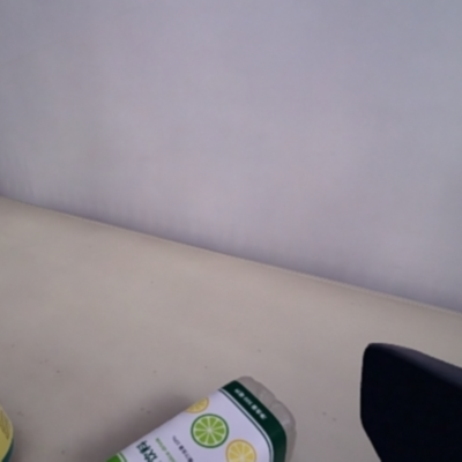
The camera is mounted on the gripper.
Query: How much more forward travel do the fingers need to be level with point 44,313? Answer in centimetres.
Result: 35.2 cm
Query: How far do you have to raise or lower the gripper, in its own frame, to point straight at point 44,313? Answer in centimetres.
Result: down 11.2 cm
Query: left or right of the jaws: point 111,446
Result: left
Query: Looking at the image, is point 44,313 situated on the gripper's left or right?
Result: left
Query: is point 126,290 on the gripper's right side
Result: nope
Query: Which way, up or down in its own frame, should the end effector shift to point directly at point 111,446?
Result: down
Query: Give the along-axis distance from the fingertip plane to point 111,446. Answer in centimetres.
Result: 20.0 cm
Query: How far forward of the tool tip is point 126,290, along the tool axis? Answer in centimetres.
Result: 38.8 cm
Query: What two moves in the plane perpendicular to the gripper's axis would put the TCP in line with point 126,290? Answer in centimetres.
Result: left 5.1 cm, down 9.6 cm
